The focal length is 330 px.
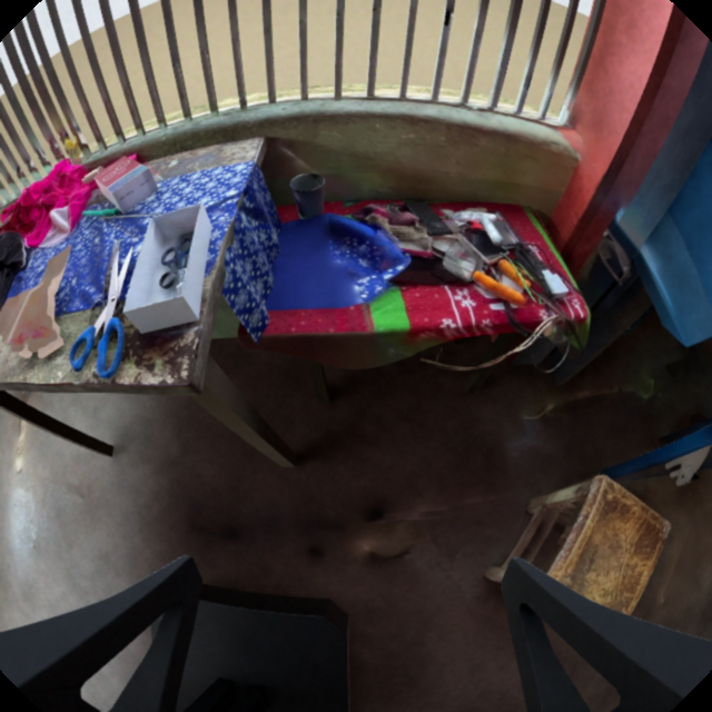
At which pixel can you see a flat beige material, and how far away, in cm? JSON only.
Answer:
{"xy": [22, 330], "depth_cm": 32.9}

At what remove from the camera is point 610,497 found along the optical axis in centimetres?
63.0

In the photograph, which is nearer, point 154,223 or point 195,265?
point 195,265

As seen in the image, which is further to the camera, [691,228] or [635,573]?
[635,573]

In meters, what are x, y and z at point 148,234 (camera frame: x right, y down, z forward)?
(-0.301, -0.177, 0.385)

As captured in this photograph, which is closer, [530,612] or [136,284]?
[530,612]

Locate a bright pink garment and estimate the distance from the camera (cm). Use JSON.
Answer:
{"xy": [41, 209], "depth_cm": 49.0}

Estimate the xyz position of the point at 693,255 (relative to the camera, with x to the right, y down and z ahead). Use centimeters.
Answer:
(86.1, -25.7, 48.3)

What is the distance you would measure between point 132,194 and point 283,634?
1113 mm

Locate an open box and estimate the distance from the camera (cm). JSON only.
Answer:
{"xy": [187, 223], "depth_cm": 42.7}

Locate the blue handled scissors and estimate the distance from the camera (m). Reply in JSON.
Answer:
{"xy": [91, 334], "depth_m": 0.346}

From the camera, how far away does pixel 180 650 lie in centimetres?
5.8

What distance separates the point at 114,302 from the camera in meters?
0.371

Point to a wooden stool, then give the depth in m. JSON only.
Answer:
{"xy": [603, 550], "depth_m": 0.569}

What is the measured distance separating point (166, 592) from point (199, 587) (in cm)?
2.2

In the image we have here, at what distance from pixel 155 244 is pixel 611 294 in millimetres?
1255

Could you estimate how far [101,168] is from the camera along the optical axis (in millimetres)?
546

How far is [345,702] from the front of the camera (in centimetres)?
53.9

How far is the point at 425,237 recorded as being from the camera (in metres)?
0.651

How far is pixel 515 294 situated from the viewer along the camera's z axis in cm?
59.3

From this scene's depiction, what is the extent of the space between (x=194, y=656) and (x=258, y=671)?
0.203m

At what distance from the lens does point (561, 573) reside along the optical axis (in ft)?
1.837
